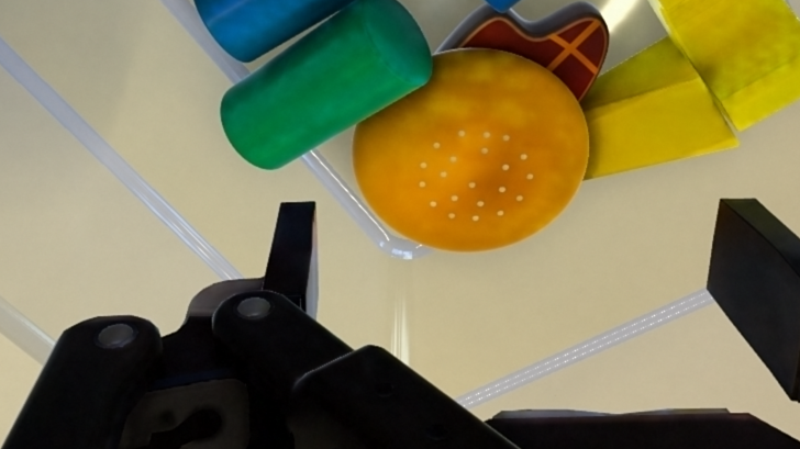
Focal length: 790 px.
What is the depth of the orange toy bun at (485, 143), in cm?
24.6
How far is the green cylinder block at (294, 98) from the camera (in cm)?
23.0
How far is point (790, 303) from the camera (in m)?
0.131
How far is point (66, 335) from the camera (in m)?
0.108
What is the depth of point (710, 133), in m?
0.231
